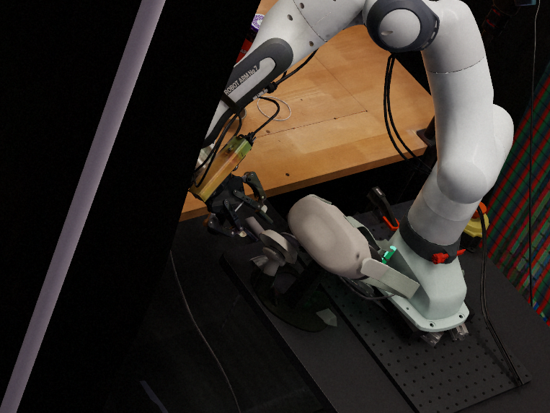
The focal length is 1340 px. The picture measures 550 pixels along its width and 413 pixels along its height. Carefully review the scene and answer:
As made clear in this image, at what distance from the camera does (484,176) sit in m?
2.376

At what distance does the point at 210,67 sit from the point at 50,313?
0.533 meters

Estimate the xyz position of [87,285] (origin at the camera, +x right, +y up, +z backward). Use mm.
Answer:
(-324, -137, -2316)

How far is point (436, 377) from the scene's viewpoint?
257.3 cm

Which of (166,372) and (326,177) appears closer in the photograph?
(326,177)

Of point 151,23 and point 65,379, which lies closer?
point 151,23

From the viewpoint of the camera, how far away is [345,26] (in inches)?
91.98

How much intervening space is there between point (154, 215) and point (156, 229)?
0.080ft

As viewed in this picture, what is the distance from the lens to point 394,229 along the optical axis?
2835mm

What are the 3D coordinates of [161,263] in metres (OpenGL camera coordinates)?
(-0.185, -0.094, -2.188)

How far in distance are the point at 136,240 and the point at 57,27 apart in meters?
0.367

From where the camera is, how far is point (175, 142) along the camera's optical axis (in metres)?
2.063

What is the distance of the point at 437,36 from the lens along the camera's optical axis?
232.3 cm

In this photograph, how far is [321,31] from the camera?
7.573 ft

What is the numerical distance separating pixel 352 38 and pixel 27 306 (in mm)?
1221

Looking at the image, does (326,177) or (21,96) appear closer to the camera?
(21,96)

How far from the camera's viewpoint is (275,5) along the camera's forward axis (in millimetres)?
2336

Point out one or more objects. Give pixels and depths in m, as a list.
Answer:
- white vr headset (342, 239): 2.442 m
- white curved disc (272, 250): 2.552 m
